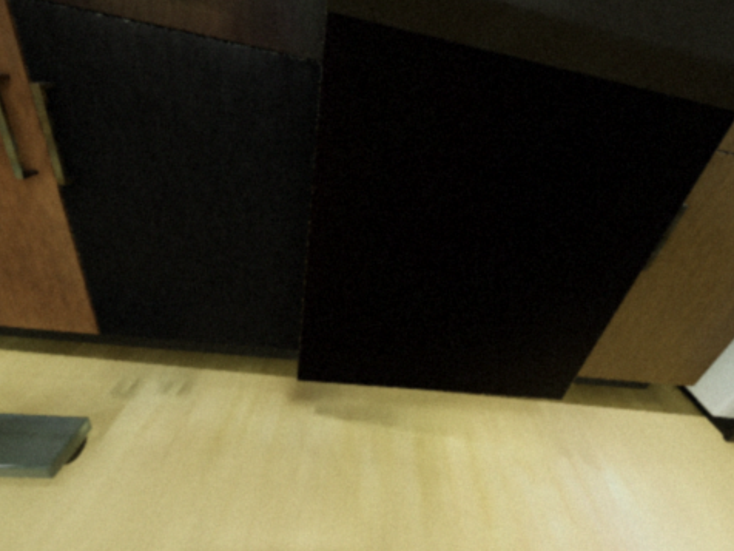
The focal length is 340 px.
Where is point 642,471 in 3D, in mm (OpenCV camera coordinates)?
(627, 435, 737)

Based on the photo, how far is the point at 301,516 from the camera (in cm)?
61.8

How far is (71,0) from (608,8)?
2.168 ft

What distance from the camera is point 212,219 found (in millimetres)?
593

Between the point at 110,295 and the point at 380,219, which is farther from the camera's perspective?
the point at 110,295

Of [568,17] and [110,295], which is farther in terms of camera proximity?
[110,295]

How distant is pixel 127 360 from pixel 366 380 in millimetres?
538

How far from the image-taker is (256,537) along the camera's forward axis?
59.0cm

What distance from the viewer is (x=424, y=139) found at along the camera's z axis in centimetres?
45.3

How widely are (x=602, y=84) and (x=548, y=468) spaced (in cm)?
74.5

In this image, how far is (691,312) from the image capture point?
0.681 meters

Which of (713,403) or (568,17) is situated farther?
(713,403)

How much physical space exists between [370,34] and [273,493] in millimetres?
730

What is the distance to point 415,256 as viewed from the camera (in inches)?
22.05

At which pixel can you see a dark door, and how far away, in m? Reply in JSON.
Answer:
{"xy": [491, 121], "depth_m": 0.435}

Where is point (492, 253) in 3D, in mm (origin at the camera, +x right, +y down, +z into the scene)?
(220, -41, 553)

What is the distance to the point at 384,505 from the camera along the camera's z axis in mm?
641

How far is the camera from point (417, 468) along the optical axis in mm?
698
